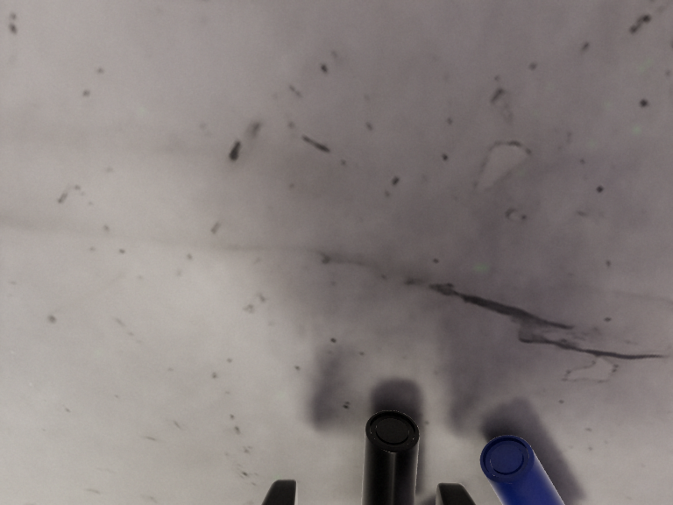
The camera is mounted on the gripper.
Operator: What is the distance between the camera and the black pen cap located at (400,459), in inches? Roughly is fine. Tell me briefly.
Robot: Looks like 4 in.
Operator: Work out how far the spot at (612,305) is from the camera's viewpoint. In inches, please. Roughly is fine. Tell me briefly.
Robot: Somewhere near 4 in.
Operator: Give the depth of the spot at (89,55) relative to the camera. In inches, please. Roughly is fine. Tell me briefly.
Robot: I'd say 3 in.
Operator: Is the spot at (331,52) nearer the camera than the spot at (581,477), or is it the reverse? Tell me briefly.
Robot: It looks like the spot at (331,52) is nearer.
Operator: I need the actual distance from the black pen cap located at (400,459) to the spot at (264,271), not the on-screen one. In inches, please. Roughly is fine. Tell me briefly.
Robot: I'd say 2 in.
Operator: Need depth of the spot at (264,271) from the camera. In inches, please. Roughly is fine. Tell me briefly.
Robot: The spot at (264,271) sits about 4 in away.
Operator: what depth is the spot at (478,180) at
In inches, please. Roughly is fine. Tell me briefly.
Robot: 3 in from the camera.
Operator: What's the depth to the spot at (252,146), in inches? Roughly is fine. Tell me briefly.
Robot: Somewhere near 3 in.
